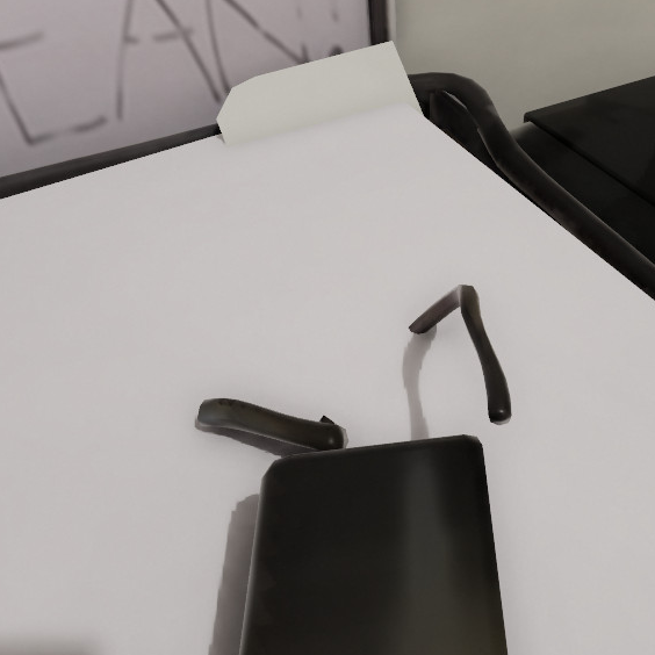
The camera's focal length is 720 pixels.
Q: Farther one, the spot at pixel x=286, y=129 or the rectangular block near x=362, y=530?
A: The spot at pixel x=286, y=129 is the more distant one.
Q: Quick one: depth of the spot at pixel x=128, y=80?
A: Somewhere near 28.1 centimetres.
Q: Find the depth of the spot at pixel x=383, y=492.
A: The camera is 12.4 centimetres from the spot at pixel x=383, y=492.
